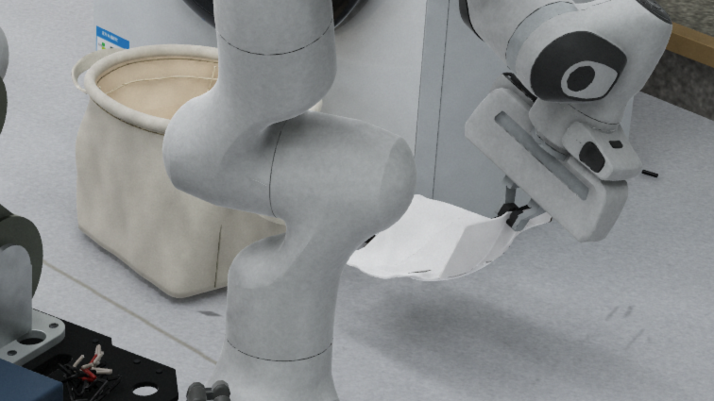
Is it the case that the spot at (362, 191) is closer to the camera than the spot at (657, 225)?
yes
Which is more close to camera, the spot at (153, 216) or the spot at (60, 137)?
the spot at (153, 216)
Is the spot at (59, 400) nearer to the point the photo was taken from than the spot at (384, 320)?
yes
